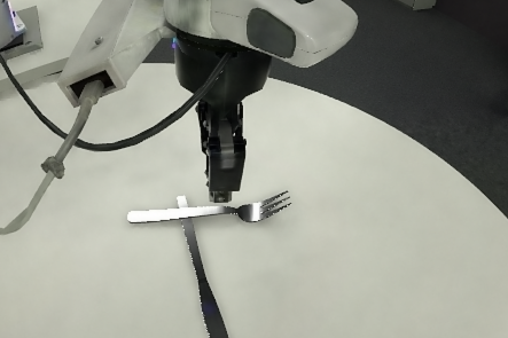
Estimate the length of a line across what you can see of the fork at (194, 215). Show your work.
Actual size ≈ 17.1 cm
Edge pixels: (141, 223), (292, 203)
Size in the image = √((292 - 141)² + (223 - 203)²) = 152 px
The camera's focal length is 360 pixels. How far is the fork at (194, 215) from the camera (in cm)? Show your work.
Depth = focal length × actual size / size in the image = 360 × 17.1 / 152 = 40.5 cm
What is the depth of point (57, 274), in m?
0.33
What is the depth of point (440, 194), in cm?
45.2
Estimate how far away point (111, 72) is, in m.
0.18
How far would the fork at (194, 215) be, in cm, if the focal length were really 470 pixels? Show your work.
Depth = focal length × actual size / size in the image = 470 × 17.1 / 152 = 52.9 cm
